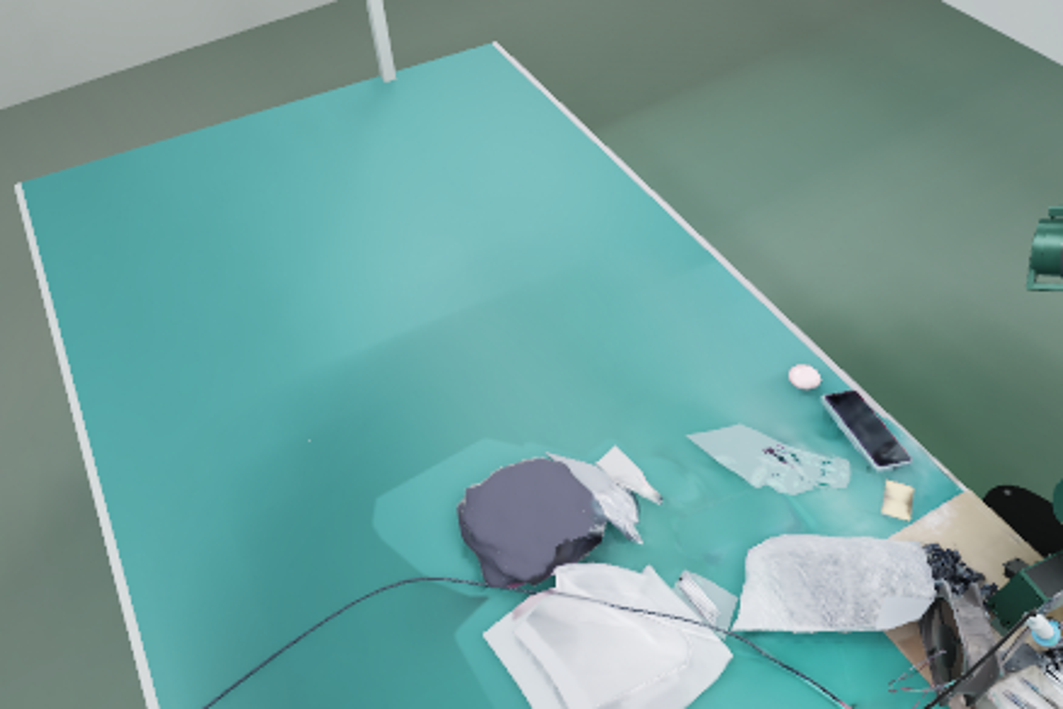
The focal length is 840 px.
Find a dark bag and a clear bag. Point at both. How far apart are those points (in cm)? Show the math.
Dark bag: at (530, 513), depth ~ 125.3 cm
Clear bag: at (751, 450), depth ~ 135.7 cm
Difference in the image plane ~ 36.3 cm
Depth difference = 135.7 - 125.3 = 10.4 cm
Straight-line distance = sqrt(difference in the image plane**2 + depth difference**2) = sqrt(36.3**2 + 10.4**2) = 37.8 cm
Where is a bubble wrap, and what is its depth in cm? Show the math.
Position in the image: (826, 586)
Edge pixels: (745, 582), (933, 582)
Size in the image = 933 - 745 = 188 px
Physical size ~ 24.8 cm
Depth = focal length * physical size / size in the image = 840 * 24.8 / 188 = 110.8 cm
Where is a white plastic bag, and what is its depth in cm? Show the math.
Position in the image: (637, 668)
Edge pixels: (530, 703), (677, 597)
Size in the image = sqrt((677 - 530)**2 + (703 - 597)**2) = 181 px
Physical size ~ 25.5 cm
Depth = focal length * physical size / size in the image = 840 * 25.5 / 181 = 118.3 cm
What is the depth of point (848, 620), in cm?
114.7
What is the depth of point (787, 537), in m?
1.24
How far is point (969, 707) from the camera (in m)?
1.10
